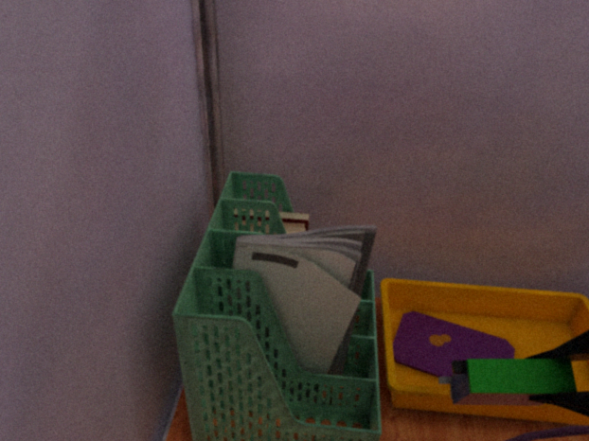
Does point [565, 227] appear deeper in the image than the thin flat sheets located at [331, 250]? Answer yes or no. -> yes
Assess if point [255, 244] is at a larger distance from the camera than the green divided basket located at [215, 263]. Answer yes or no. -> no
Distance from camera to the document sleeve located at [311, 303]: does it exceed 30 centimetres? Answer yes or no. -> yes
